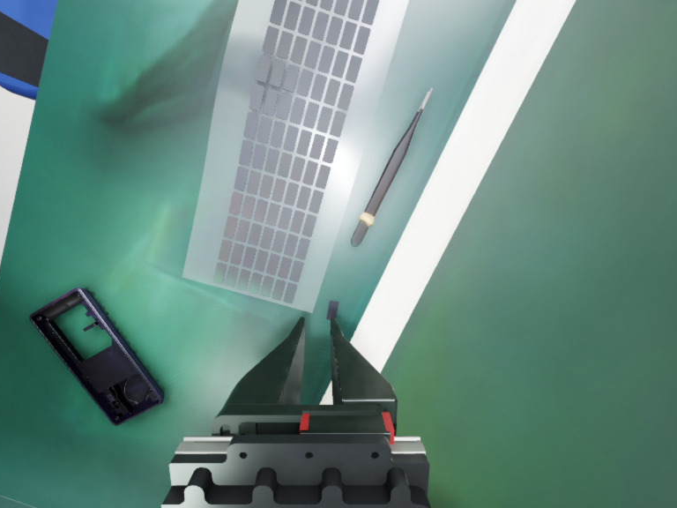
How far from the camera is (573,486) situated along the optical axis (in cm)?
28.7

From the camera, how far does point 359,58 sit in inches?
7.91

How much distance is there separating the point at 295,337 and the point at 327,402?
0.15 m

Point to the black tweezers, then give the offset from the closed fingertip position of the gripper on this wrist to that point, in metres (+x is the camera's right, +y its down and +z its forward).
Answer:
(389, 171), offset (0.052, -0.118, 0.034)

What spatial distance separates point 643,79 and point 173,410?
1.590 ft

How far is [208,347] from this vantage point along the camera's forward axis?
0.24 m

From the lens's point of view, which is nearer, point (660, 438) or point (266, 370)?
point (266, 370)

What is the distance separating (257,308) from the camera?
0.776 ft

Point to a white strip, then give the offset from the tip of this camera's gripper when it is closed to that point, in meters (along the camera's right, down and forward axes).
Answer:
(457,185), offset (0.109, -0.110, 0.046)

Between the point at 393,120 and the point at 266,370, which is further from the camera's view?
the point at 393,120

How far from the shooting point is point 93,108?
0.20m

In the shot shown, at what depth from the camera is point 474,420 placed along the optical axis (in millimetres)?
269

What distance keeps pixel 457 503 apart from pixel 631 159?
35.6 centimetres

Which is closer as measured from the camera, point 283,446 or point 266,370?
point 283,446

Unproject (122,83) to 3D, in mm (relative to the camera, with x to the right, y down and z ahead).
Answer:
(-167, -131, 200)

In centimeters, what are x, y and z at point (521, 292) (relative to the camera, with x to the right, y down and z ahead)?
(15.9, 3.4, 24.6)

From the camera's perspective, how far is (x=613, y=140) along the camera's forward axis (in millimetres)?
226

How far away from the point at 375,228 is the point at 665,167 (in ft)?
0.78

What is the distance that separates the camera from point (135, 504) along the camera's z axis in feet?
0.89
